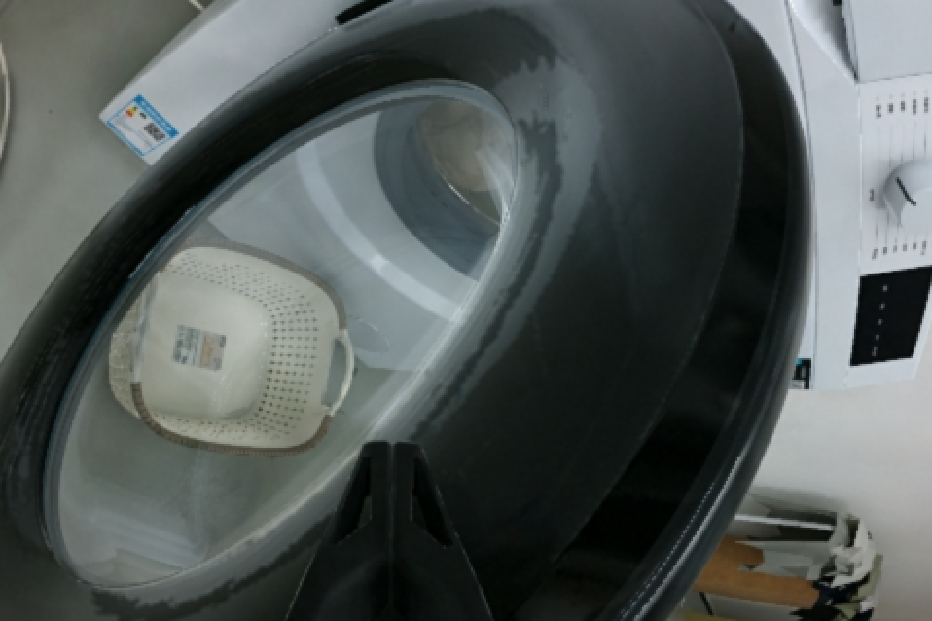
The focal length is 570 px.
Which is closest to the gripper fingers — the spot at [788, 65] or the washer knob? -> The spot at [788, 65].
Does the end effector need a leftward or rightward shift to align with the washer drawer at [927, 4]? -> Right.
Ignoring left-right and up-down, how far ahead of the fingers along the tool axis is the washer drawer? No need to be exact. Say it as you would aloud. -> Nineteen centimetres.
